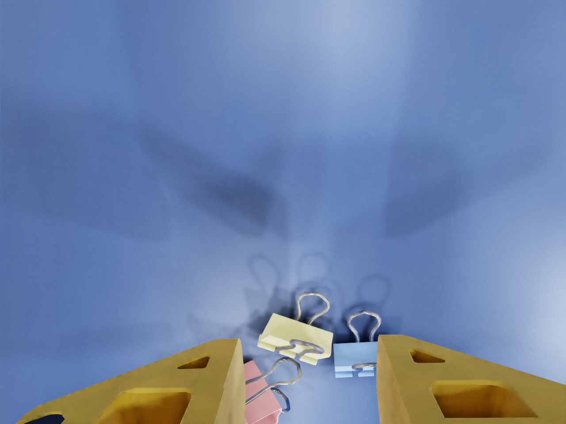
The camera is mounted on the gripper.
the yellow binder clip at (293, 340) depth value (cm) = 10.4
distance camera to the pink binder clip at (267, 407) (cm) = 11.3
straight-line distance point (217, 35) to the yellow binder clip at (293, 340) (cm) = 6.0
